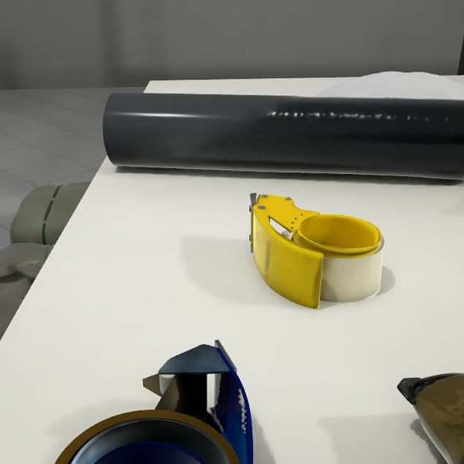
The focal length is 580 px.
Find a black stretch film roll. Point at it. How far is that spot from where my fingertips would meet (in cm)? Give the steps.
Where the fingertips would meet: at (168, 430), depth ~ 13.0 cm
Black stretch film roll: at (139, 135), depth ~ 81.1 cm
Forward = object depth - fingertip depth = 81.1 - 13.0 = 68.1 cm
Right of the fingertips ~ -6.3 cm
Down from the fingertips ~ -18.0 cm
Total distance = sqrt(forward**2 + right**2 + down**2) = sqrt(68.1**2 + (-6.3)**2 + (-18.0)**2) = 70.7 cm
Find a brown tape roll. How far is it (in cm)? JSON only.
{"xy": [186, 432], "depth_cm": 30.9}
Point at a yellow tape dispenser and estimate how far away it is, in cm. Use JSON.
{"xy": [304, 272], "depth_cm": 50.0}
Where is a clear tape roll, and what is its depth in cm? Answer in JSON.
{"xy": [342, 288], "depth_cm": 51.2}
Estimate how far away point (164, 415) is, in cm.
31.6
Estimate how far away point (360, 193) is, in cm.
75.5
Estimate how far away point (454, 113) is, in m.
0.74
